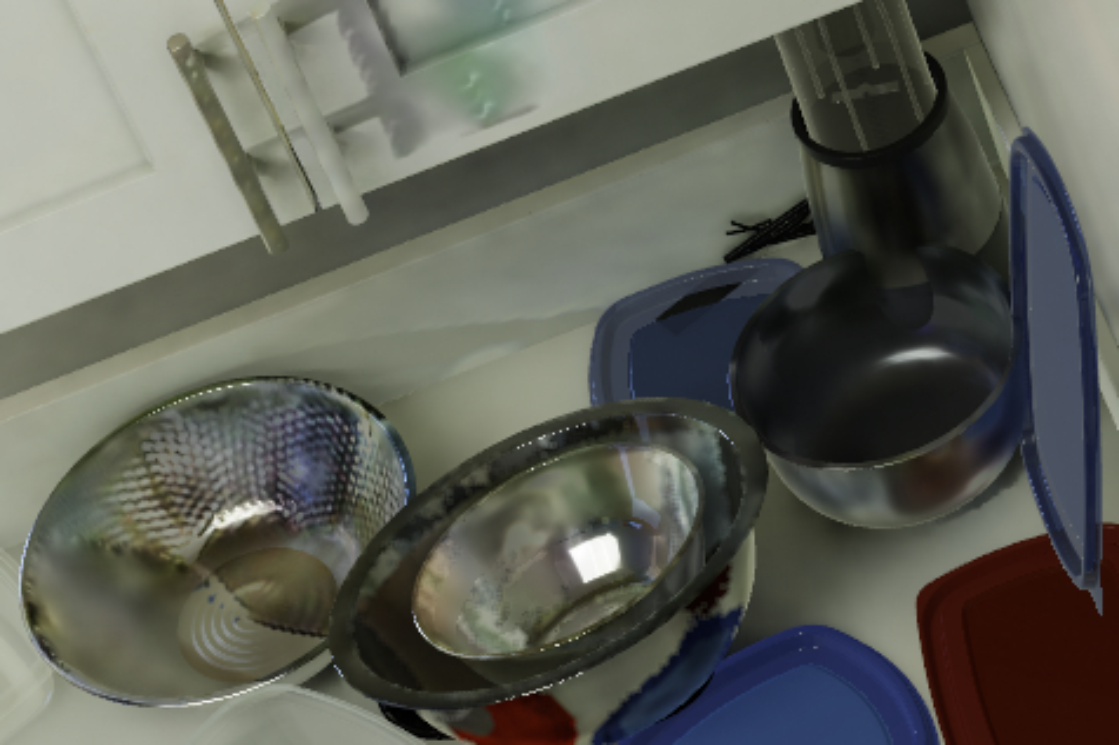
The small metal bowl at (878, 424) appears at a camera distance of 10 feet.
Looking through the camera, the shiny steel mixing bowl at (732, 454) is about 10 feet away.
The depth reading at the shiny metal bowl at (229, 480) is 10 feet.
